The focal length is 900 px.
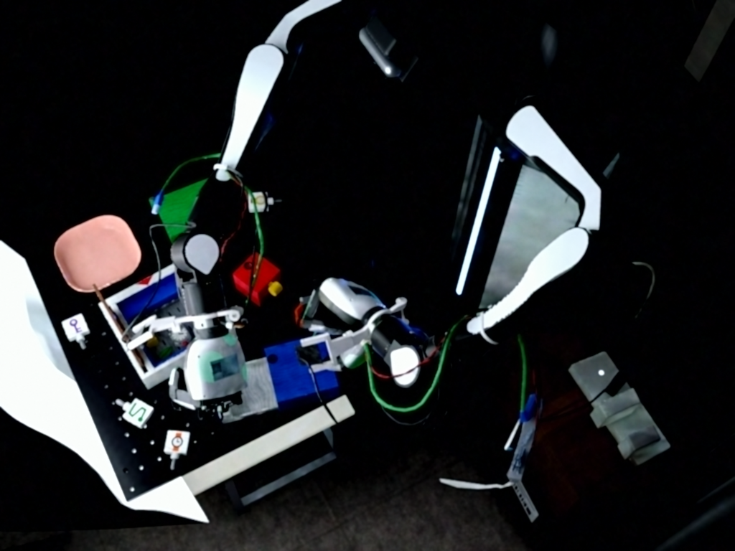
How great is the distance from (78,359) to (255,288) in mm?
312

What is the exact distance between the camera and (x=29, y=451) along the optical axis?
1529 millimetres

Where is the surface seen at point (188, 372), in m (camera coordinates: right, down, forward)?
(-0.253, 0.137, 1.273)

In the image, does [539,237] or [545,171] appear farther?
[539,237]

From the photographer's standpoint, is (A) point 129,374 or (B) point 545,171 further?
(A) point 129,374

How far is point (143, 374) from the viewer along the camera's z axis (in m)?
1.420

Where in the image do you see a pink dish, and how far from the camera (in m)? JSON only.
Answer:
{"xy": [98, 259], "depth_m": 1.563}

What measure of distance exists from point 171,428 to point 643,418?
88.8 cm

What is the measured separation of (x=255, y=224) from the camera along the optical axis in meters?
1.607

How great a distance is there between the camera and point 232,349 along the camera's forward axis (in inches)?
51.10

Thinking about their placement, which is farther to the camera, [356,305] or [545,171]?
[356,305]

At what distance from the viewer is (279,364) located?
56.41 inches

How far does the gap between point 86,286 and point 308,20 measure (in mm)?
591

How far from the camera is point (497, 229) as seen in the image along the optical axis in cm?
176.6

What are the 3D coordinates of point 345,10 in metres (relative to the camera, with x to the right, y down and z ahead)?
(-0.033, -0.397, 1.348)

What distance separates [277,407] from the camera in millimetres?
1435

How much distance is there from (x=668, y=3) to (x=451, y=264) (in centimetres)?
98.2

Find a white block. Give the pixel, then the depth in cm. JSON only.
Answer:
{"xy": [80, 328], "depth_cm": 149.1}

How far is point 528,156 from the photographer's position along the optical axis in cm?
117.8
